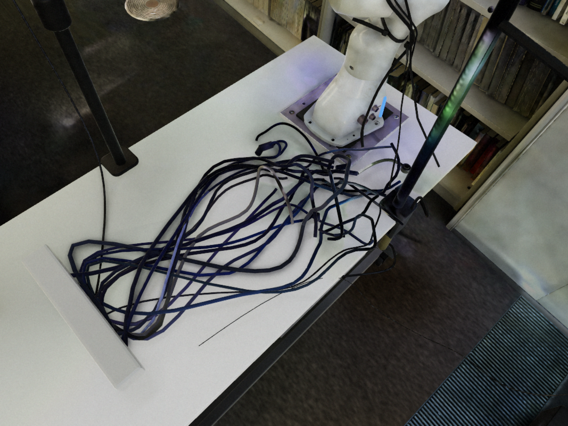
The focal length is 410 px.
Camera distance of the spot at (x=377, y=287)? [metres] Round it.
1.7

How far from the camera would you say the spot at (x=488, y=293) is? [metres] Round it.
1.7

depth from camera for the spot at (x=321, y=30)
[metres] Round it.
1.9

Range to the spot at (x=82, y=375)? [metres] Round it.
0.7

What's the camera's distance to the spot at (x=255, y=401)? [metres] Round it.
1.4

Check whether the distance from the camera to the spot at (x=30, y=209) exceeds 0.4 m.
yes

